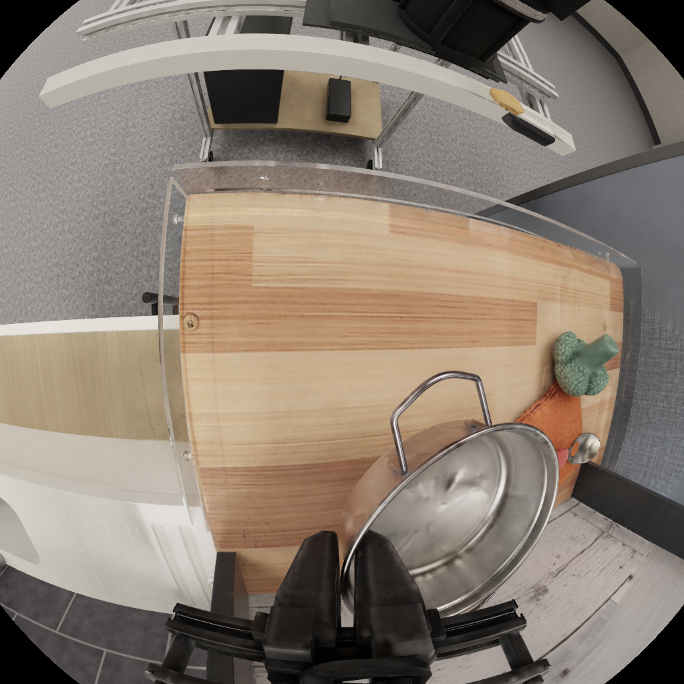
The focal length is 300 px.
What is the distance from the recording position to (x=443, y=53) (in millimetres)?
136

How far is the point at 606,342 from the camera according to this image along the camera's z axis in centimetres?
14.1

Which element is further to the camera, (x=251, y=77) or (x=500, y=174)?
(x=500, y=174)

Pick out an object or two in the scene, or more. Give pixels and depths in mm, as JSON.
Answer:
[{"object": "spoon", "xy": [582, 453], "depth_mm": 199}, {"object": "silver metal pot", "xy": [445, 490], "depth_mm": 115}, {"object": "green toy", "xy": [571, 374], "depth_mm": 163}, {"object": "white cabinet", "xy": [51, 328], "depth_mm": 196}]

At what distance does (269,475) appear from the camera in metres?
0.144

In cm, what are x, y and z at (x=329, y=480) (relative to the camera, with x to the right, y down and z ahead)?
(-0.7, 7.7, 15.3)

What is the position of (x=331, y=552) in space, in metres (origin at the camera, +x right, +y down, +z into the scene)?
(-0.003, 0.068, 0.079)

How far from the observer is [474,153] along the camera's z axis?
82.0 cm

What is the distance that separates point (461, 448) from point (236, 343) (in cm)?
11.3

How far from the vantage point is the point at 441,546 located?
0.395 feet

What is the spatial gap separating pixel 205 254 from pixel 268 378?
68 millimetres

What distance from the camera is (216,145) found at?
0.632 m

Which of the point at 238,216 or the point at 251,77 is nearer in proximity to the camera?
the point at 238,216

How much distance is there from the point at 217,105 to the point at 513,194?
991mm

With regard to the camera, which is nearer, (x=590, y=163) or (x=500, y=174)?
(x=500, y=174)

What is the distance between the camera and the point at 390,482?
85 mm

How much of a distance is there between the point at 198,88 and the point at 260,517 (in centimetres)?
67.5

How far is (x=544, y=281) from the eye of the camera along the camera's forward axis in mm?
180
